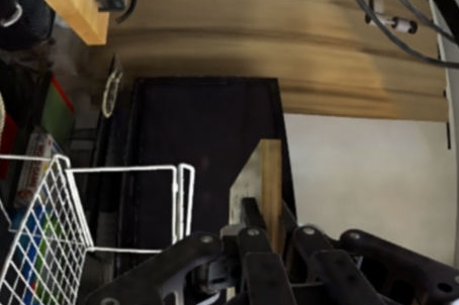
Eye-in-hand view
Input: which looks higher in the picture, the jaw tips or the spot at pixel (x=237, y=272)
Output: In the picture, the jaw tips appear higher than the spot at pixel (x=237, y=272).
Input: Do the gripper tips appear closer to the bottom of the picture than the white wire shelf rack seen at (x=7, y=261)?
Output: No.
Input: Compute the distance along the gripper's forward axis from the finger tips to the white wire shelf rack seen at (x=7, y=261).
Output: I'd say 121 millimeters.
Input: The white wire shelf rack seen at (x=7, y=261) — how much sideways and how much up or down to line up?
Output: That's 255 millimeters left and 121 millimeters down.
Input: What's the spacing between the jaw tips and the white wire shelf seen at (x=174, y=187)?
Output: Around 355 millimeters, I'd say.
